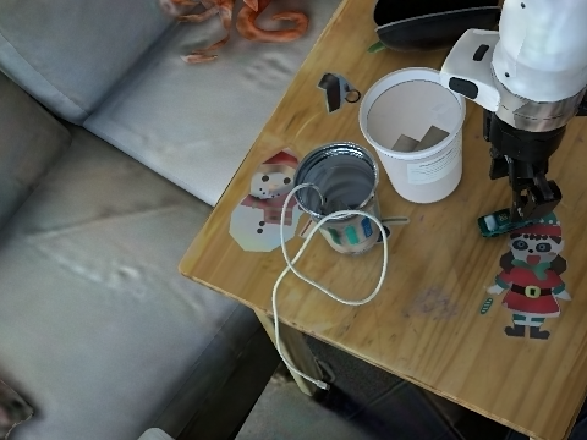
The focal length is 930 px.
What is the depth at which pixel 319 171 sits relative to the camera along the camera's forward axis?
3.515 ft

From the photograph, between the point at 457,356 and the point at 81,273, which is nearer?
the point at 457,356

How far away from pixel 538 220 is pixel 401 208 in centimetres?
16.1

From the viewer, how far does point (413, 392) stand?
157.0 cm

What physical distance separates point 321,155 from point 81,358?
85.3cm

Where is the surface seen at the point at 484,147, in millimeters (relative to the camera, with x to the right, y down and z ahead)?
(233, -89, 1136)

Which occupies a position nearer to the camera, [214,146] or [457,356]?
[457,356]

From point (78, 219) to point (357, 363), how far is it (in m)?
0.652

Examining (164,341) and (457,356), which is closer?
(457,356)

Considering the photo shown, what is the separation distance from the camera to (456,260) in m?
1.076

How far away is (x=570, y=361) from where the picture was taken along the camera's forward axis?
99.2 centimetres

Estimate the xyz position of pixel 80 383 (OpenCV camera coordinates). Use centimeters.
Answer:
(-39.1, 29.9, 169.3)

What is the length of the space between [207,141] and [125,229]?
9.45 inches

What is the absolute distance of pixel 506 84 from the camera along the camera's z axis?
2.697 ft

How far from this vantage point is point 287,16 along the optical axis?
77.10 inches

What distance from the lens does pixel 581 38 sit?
748 mm

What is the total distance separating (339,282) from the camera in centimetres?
109.9

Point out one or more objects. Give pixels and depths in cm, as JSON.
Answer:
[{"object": "white cable", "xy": [274, 292], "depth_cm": 105.3}, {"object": "plush octopus", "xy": [294, 33], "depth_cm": 192.7}]
